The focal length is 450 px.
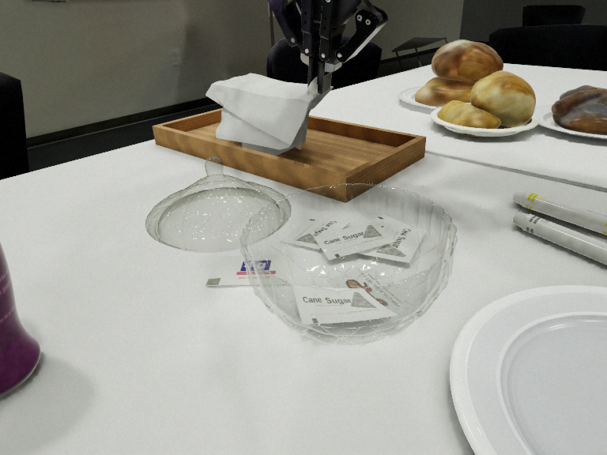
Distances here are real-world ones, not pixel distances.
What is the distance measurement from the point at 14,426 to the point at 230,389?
10.1 cm

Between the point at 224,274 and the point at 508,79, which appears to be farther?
the point at 508,79

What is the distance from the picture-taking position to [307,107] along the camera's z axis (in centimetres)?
49.0

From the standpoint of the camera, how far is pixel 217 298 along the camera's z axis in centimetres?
30.3

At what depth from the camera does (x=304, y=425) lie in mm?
212

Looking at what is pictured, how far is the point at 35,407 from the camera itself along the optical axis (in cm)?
23.0

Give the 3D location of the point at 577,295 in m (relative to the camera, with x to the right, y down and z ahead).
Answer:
(0.169, 0.042, 0.271)

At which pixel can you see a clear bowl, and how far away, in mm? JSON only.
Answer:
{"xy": [292, 244], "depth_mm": 312}

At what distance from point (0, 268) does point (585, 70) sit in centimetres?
118.7

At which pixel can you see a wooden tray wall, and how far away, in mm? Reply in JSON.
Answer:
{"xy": [295, 173], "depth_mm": 457}

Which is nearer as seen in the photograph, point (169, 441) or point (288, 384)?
point (169, 441)

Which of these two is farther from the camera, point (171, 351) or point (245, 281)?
point (245, 281)

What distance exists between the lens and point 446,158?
52.7 centimetres

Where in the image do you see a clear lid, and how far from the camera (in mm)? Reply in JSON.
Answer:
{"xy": [214, 219], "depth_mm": 356}

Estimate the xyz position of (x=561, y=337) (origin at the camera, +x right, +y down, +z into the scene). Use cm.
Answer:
(14.8, 6.3, 25.2)

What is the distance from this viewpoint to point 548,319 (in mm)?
258

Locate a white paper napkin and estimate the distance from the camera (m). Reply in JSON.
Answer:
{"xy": [273, 113], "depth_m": 0.508}

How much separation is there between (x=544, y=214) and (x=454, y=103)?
0.286 m

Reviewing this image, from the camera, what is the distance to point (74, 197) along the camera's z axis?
0.461 meters

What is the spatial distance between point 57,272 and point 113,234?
2.35 inches

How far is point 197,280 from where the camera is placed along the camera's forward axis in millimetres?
323
